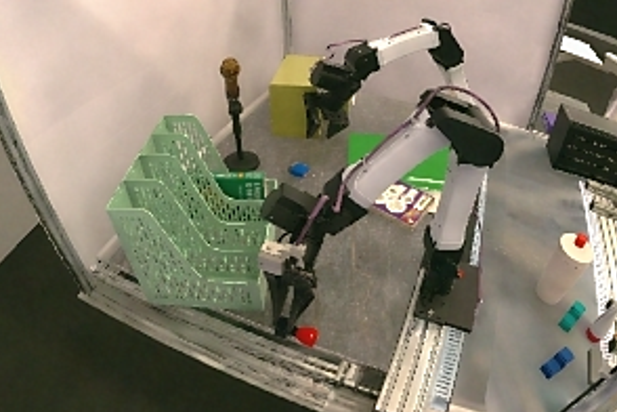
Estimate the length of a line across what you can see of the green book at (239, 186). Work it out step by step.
Physical size ≈ 11.2 cm
Edge pixels: (218, 186), (266, 186)
Size in pixels = 266 - 218 = 48 px
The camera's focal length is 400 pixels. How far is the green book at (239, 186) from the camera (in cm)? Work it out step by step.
Distance = focal length · physical size / size in pixels = 400 · 11.2 / 48 = 93.3 cm
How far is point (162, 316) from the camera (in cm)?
87.1
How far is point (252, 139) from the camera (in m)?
1.268
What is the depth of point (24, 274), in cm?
188.6
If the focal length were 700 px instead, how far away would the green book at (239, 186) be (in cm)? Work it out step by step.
Distance = focal length · physical size / size in pixels = 700 · 11.2 / 48 = 163.3 cm
